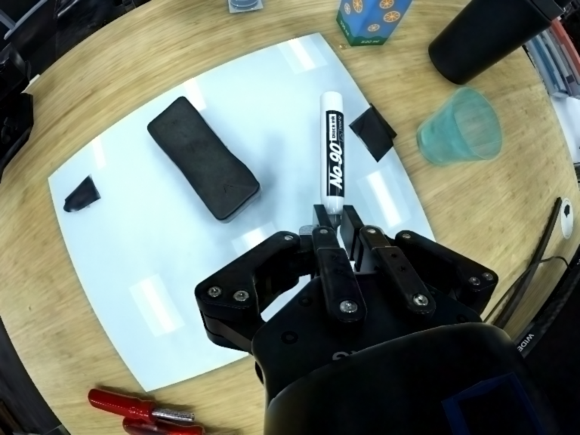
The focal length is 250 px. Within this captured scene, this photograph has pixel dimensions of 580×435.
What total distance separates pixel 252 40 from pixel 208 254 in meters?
0.254

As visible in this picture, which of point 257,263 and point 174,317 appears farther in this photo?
point 174,317

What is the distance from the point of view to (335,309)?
7.1 cm

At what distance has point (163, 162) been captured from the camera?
0.233m

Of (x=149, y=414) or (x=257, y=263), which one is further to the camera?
(x=149, y=414)

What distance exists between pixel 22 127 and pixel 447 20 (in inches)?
28.01

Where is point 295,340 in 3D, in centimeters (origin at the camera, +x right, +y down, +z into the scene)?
(0.2, 3.6, 6.7)

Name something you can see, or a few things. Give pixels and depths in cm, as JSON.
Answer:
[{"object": "black block", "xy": [197, 137], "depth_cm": 20.9}, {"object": "red screwdriver", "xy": [131, 402], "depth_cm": 20.2}, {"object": "teal cup", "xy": [460, 119], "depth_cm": 23.7}, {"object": "white marker", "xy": [335, 176], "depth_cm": 16.4}, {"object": "black bottle", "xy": [491, 39], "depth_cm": 17.0}]

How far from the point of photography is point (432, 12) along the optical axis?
0.932ft

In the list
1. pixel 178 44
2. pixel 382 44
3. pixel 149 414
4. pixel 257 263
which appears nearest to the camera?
pixel 257 263

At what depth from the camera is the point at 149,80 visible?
23.7 centimetres

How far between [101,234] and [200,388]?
20.8 cm

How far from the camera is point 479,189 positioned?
0.276 meters

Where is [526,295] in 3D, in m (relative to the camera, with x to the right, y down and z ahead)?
(0.414, 0.137, 0.285)

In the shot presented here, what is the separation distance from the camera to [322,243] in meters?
0.114

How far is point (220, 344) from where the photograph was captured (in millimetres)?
89

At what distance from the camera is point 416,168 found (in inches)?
10.44

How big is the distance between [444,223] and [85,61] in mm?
538
